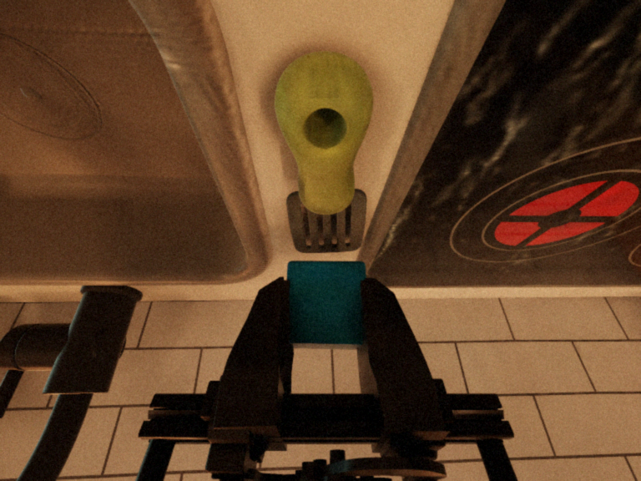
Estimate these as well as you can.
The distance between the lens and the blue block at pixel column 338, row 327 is 3.6 in.
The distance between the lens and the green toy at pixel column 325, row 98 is 2.1 in.
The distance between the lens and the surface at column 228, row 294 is 8.4 in.
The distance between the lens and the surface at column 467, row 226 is 4.9 in.
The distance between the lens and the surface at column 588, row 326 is 9.1 in.
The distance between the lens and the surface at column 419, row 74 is 2.7 in.
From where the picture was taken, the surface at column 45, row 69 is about 5.0 in away.
